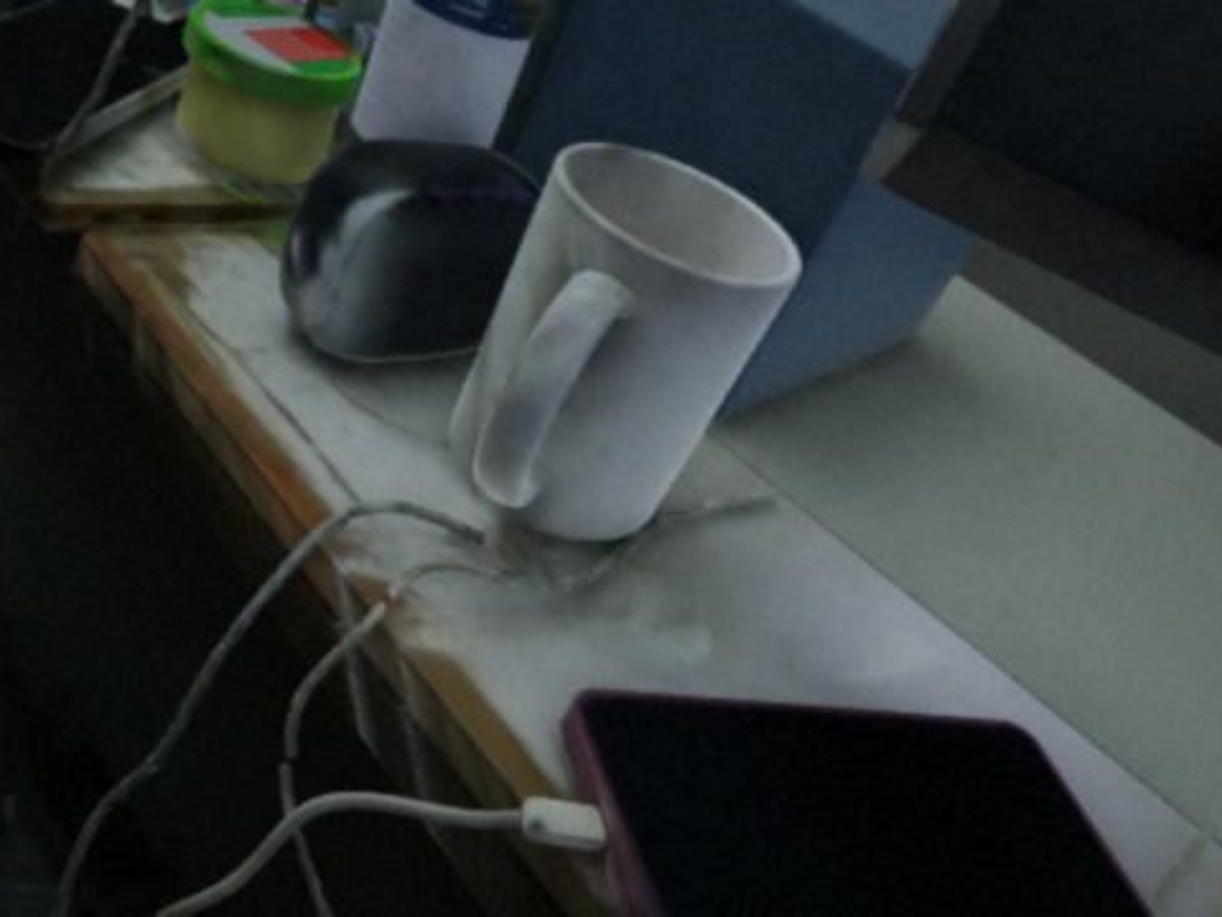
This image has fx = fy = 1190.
The white mug at x=540, y=416 is approximately 3 inches in width.
The camera sees the cable at x=138, y=780 at a depth of 14 inches.
From one end to the other, the white mug at x=540, y=416 is roughly 5 inches.
The distance of the dark cable at x=19, y=220 from the white mug at x=540, y=416 is about 9 inches.
